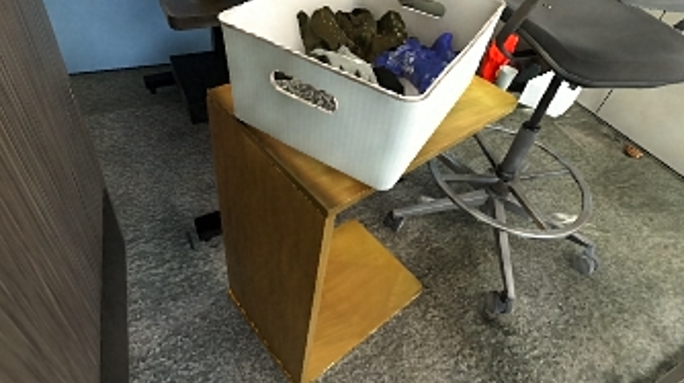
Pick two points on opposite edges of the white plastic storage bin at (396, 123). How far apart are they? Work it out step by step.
Real span: about 33.4 cm
Edge pixels: (251, 0), (455, 102)
Span in pixels = sqrt((455 - 251)^2 + (102 - 0)^2) = 228 px
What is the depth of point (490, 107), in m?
0.736
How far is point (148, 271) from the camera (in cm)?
113.3
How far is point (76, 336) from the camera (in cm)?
61.0
